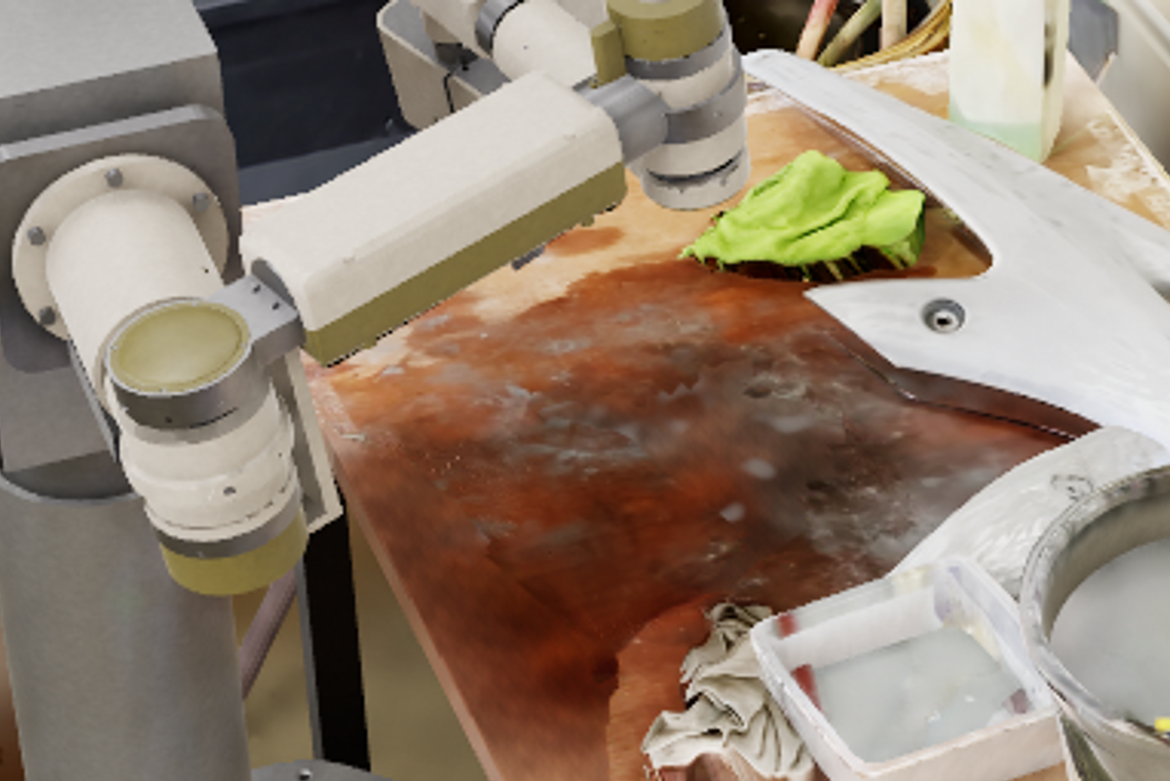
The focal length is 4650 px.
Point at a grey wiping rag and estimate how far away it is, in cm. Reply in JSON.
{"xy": [727, 745], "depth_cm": 305.9}
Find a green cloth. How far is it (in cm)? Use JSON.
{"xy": [800, 231], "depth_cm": 351.7}
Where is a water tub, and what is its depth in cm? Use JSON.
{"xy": [880, 660], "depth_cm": 316.0}
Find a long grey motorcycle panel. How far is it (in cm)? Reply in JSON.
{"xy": [1045, 344], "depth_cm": 337.3}
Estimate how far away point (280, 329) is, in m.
2.577
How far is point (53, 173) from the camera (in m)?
2.724
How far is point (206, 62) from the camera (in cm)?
275.8
